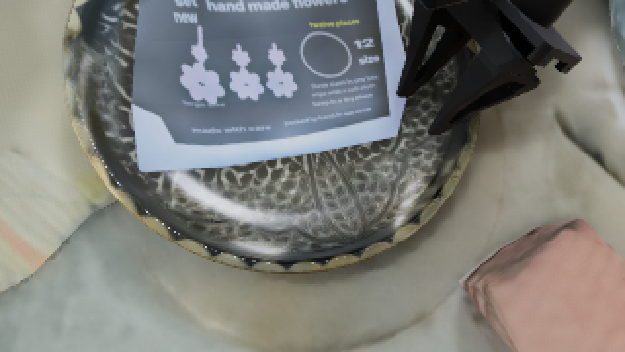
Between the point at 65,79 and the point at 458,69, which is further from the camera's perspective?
the point at 458,69

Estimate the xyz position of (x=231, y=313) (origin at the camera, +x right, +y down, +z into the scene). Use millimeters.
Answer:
(-55, 100, 365)

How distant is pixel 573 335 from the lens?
1.087 ft

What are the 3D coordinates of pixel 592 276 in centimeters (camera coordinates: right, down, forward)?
(21.4, 7.6, 34.2)

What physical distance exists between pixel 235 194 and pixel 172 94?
3.14 inches

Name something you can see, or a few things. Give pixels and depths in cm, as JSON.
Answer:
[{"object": "pink brick", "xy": [557, 280], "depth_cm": 33.9}, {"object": "printed paper sheet", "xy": [309, 65], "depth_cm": 39.1}, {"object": "small engraved plate", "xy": [307, 210], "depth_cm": 36.5}]

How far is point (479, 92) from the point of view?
29.4 cm

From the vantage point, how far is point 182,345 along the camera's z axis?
35.9 centimetres

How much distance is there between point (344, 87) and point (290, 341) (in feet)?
0.642

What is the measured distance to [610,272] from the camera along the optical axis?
0.347m

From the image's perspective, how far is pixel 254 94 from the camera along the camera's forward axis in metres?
0.381

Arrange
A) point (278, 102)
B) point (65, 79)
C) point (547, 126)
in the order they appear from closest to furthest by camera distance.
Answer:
point (65, 79), point (278, 102), point (547, 126)

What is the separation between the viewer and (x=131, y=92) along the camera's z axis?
366 millimetres

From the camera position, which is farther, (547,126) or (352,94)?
(547,126)

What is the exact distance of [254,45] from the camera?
1.278ft

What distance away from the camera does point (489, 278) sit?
34.2cm

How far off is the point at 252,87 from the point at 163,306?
0.552ft

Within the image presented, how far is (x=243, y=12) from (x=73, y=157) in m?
0.157
